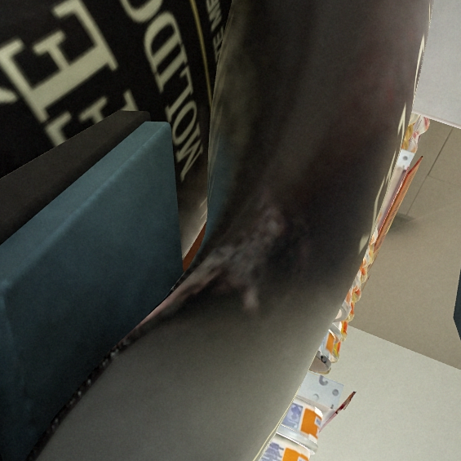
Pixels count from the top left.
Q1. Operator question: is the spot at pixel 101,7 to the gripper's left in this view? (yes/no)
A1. yes

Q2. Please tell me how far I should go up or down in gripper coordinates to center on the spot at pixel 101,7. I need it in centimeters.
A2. 2.8 cm up

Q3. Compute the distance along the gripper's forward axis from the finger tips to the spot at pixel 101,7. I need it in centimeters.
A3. 0.5 cm

